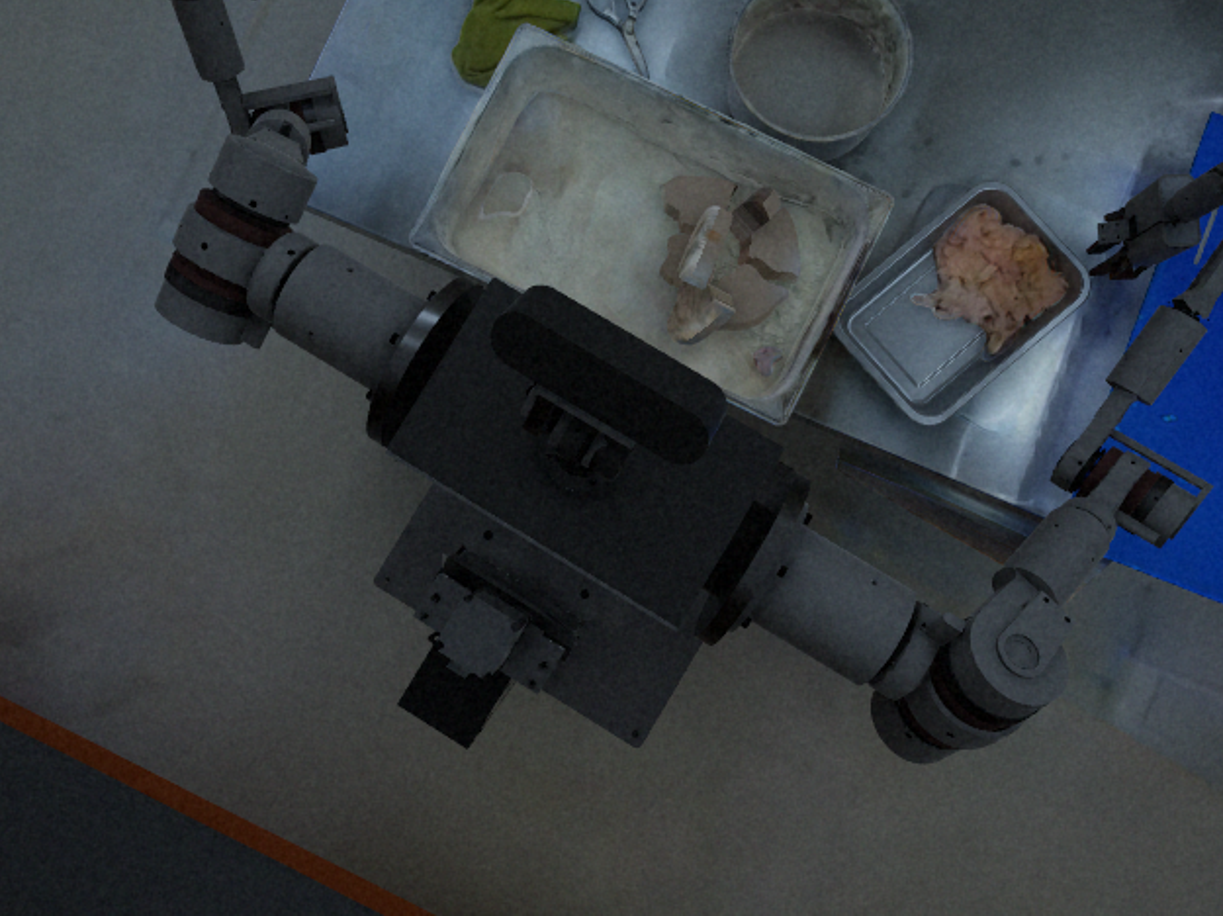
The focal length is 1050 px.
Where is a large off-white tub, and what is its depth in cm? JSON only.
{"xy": [838, 194], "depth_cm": 134.4}
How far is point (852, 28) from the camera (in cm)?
145.9
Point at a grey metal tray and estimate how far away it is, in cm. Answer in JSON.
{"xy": [942, 361], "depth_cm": 142.6}
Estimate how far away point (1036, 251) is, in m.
1.40
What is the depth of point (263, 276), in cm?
90.1
